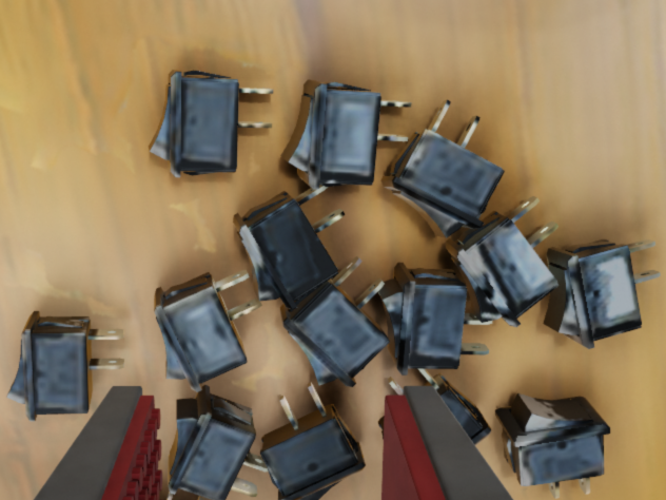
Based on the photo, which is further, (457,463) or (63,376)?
(63,376)

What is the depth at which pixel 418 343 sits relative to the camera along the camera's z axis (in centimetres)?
18.9

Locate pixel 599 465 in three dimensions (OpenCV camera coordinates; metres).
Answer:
(0.059, 0.048, 0.200)

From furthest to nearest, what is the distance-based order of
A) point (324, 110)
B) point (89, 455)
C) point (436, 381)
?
point (436, 381) → point (324, 110) → point (89, 455)

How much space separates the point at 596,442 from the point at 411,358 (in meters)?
0.05

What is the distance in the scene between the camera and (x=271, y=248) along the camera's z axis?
182 millimetres

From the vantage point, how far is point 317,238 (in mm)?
184

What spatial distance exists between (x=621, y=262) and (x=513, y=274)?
2.2 cm

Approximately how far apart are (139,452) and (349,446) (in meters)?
0.08

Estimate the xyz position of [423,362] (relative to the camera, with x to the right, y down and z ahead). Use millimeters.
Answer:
(19, 24, 190)

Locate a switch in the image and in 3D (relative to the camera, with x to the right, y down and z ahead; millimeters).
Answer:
[456,176], at (25, -15, 182)

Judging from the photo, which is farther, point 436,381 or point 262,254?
point 436,381

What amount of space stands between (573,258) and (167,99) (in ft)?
0.29

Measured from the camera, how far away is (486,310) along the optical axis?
0.620ft

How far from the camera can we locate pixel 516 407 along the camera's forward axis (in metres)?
0.20

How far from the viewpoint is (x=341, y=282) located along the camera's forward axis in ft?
0.62

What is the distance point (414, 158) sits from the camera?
180 millimetres

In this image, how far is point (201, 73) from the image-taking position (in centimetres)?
17.8
